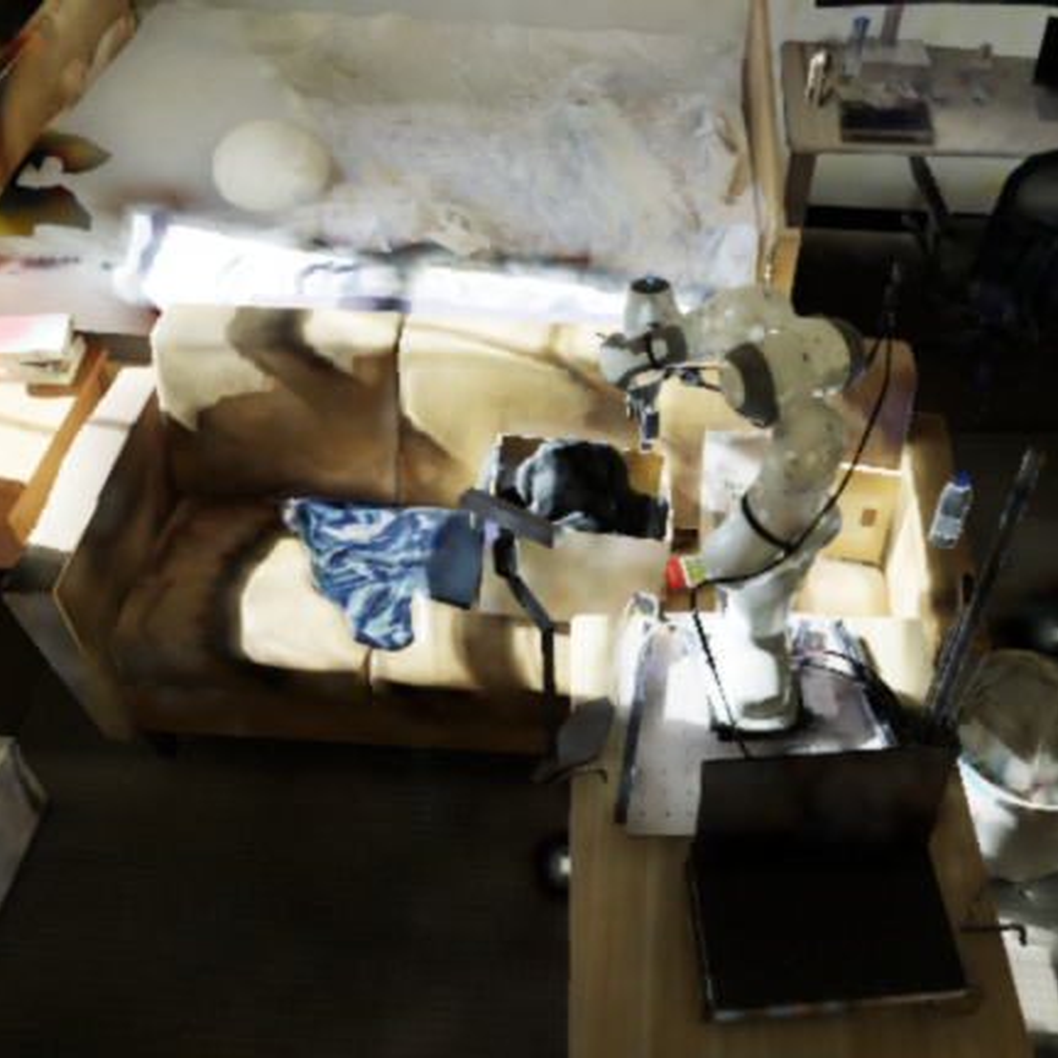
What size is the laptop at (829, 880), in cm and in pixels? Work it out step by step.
Real span ≈ 36.4 cm
Opposite edges: (820, 752), (838, 1006)
Apparent span = √((838 - 820)² + (1006 - 752)²) = 255 px
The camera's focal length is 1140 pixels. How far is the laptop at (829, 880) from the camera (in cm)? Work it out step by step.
Depth = focal length · real span / apparent span = 1140 · 36.4 / 255 = 162.7 cm
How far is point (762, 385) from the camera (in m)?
1.57
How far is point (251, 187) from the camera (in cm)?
305.8
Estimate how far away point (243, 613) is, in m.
2.51
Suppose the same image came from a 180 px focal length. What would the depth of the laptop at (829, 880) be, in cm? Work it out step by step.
Depth = focal length · real span / apparent span = 180 · 36.4 / 255 = 25.7 cm
